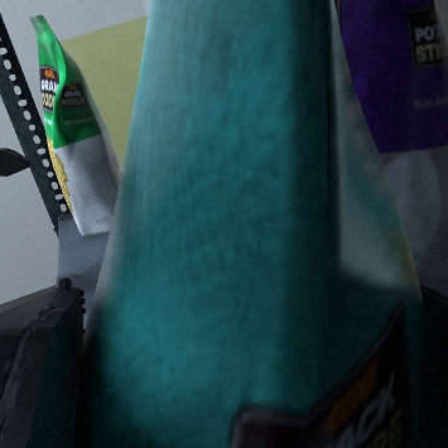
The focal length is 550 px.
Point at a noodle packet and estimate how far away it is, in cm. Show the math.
Position in the image: (82, 130)
Endpoints: (45, 133), (100, 113)
Size in pixels = √((100 − 45)² + (133 − 113)²) = 59 px
Physical size ≈ 7.7 cm
Distance from the camera = focal length × physical size ÷ size in pixels = 550 × 7.7 ÷ 59 = 71.8 cm
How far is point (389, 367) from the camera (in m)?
0.067
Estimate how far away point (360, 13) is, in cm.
29.8
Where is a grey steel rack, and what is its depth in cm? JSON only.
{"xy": [24, 135], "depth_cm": 82.7}
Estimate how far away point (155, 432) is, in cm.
6.6
